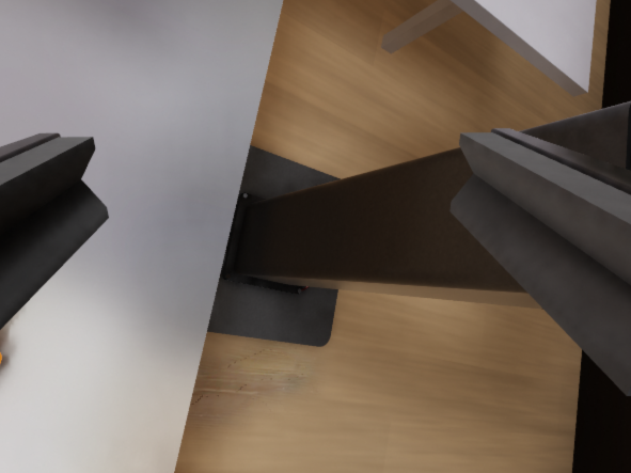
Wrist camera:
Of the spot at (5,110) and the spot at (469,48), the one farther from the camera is the spot at (469,48).
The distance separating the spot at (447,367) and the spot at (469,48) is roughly 1046 millimetres.
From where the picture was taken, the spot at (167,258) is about 277 millimetres away.
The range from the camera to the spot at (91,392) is 251 millimetres.
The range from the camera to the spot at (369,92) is 1240 millimetres.
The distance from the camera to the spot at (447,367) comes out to 1351 millimetres.
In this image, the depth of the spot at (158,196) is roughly 276 millimetres.
